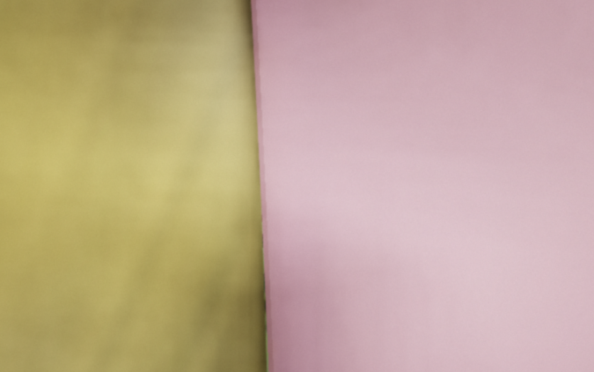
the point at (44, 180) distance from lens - 130 millimetres.
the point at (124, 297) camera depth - 130 millimetres.
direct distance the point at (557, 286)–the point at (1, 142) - 100 millimetres.
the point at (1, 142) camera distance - 130 millimetres.
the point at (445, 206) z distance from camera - 125 millimetres.
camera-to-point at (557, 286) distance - 125 millimetres.
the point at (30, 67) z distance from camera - 130 millimetres.
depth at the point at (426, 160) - 125 millimetres.
